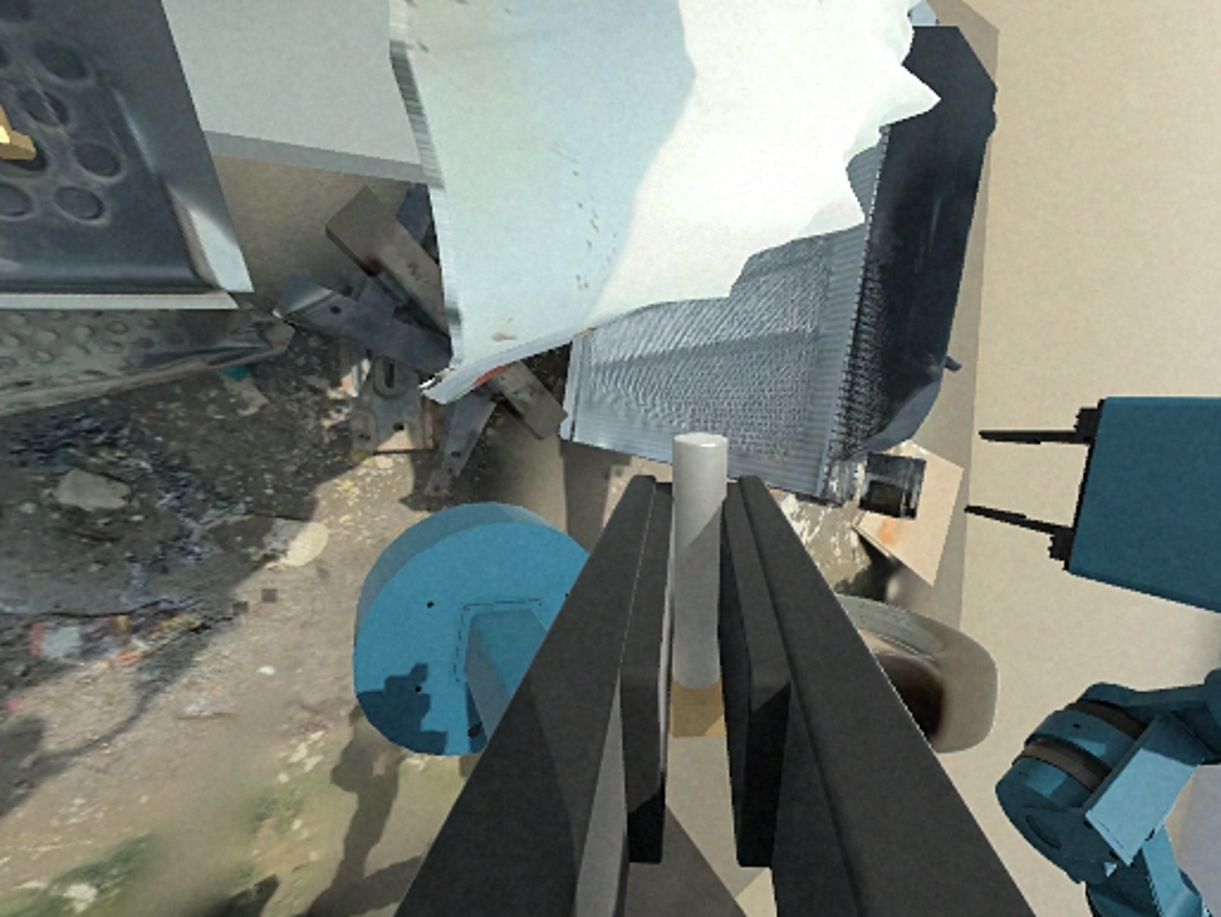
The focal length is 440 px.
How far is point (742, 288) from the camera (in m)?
0.730
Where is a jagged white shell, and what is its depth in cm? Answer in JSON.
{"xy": [758, 89], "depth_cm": 14.3}
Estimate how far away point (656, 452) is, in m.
0.893
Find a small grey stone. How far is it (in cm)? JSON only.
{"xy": [110, 497], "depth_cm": 83.1}
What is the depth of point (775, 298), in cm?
66.6
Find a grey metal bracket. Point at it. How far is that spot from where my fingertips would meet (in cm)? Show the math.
Where the fingertips would meet: pixel (696, 543), depth ~ 7.5 cm
Grey metal bracket: pixel (466, 426), depth ~ 111.8 cm
Forward = object depth - fingertip depth = 111.8 - 7.5 = 104.3 cm
Right of the fingertips ~ -52.6 cm
Down from the fingertips ~ -11.2 cm
Straight-line distance = sqrt(forward**2 + right**2 + down**2) = sqrt(104.3**2 + (-52.6)**2 + (-11.2)**2) = 117.3 cm
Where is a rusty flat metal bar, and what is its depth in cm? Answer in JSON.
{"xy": [371, 253], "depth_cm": 94.0}
